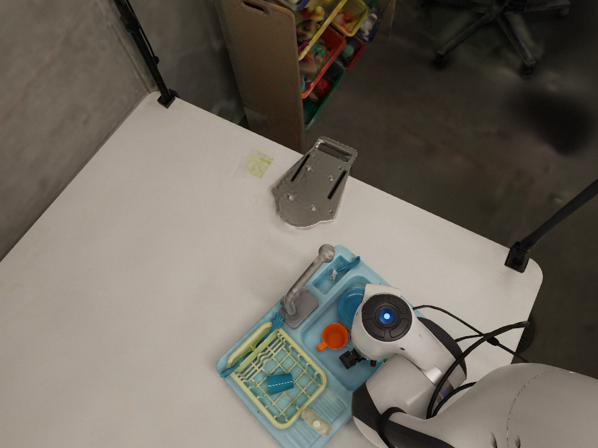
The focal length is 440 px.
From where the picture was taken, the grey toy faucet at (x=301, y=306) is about 94cm away.
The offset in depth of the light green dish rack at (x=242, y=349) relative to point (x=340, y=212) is -23cm.
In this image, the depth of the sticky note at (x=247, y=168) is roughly 122cm.
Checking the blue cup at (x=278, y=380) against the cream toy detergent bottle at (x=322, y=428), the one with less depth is the cream toy detergent bottle.
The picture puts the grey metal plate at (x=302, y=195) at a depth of 115cm.
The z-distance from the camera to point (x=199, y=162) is 124cm.
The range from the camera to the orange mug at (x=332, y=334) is 98cm.
